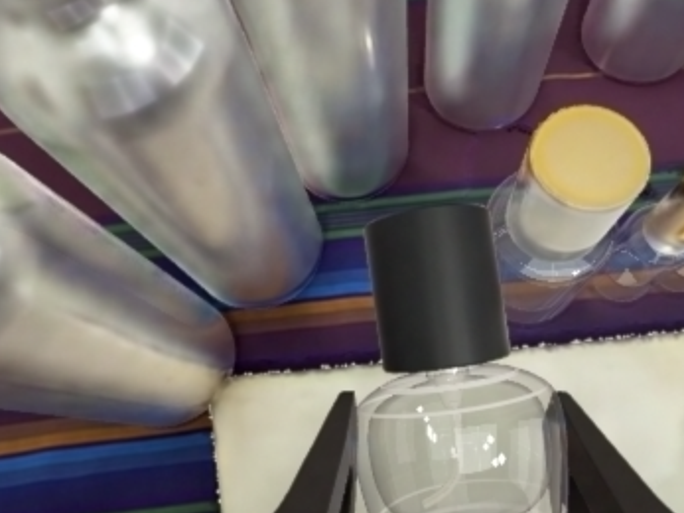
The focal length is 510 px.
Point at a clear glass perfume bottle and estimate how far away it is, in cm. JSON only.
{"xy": [450, 508], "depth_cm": 8.8}
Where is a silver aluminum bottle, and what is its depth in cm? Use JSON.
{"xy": [160, 131], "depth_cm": 10.7}
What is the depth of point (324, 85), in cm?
15.4
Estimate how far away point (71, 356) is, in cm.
11.7
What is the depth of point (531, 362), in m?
0.196
